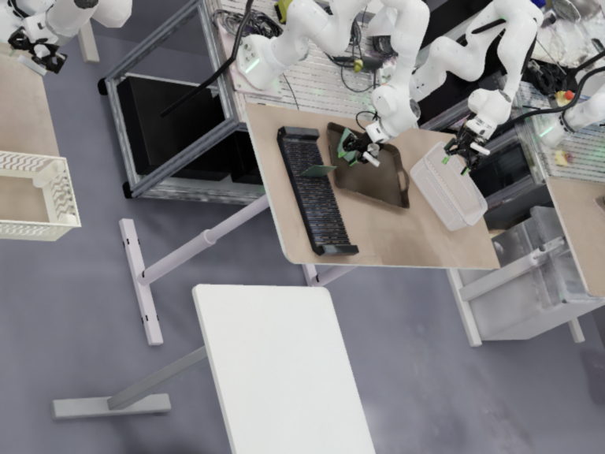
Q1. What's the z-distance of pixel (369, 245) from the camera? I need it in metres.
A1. Roughly 4.62 metres.

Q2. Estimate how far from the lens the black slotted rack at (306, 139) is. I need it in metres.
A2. Roughly 4.57 metres.

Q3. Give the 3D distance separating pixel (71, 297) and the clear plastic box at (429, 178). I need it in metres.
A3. Roughly 1.42 metres.

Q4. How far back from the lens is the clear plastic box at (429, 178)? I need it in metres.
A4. Roughly 4.92 metres.

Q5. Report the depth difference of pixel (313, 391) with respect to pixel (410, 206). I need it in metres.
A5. Roughly -0.81 metres.

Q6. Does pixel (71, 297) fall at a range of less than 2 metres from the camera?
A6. No.

